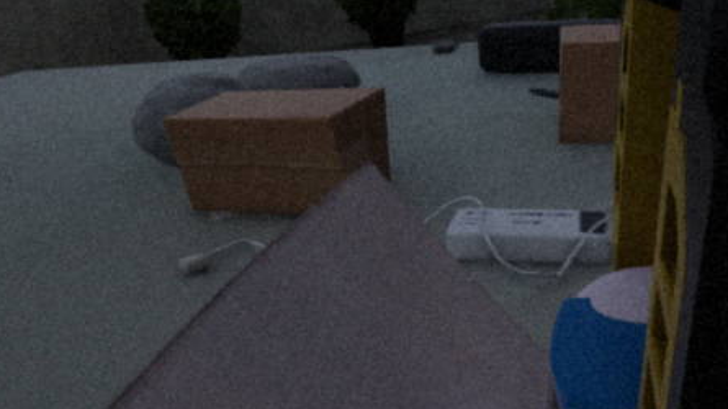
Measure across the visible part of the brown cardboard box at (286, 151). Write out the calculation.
Actual size ≈ 24.8 cm
Edges: (175, 155), (389, 149)
Apparent size = √((389 - 175)² + (155 - 149)²) = 214 px
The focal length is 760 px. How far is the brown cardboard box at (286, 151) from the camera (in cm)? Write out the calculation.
Distance from the camera = focal length × actual size / apparent size = 760 × 24.8 / 214 = 88.1 cm
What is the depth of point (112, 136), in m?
1.347
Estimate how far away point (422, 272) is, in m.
0.177
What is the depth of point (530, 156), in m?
1.029
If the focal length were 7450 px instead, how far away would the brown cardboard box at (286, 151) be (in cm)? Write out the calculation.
Distance from the camera = focal length × actual size / apparent size = 7450 × 24.8 / 214 = 863.4 cm
